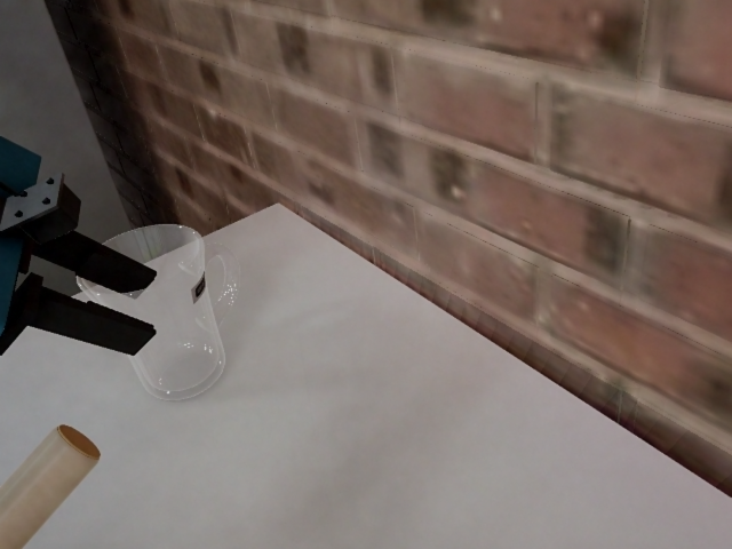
distance from camera to the wooden mug tree seen at (x=24, y=516): 10.3cm
the spot at pixel (x=669, y=180) distance to camera: 31.4cm
viewer distance to the spot at pixel (x=683, y=20): 27.5cm
line length the wooden mug tree seen at (x=24, y=516) to the spot at pixel (x=411, y=120): 38.5cm
depth reading for the spot at pixel (x=686, y=329): 34.8cm
point-to-point distance the spot at pixel (x=125, y=178)–the spot at pixel (x=658, y=122): 105.4cm
the spot at pixel (x=344, y=144) depth: 53.5cm
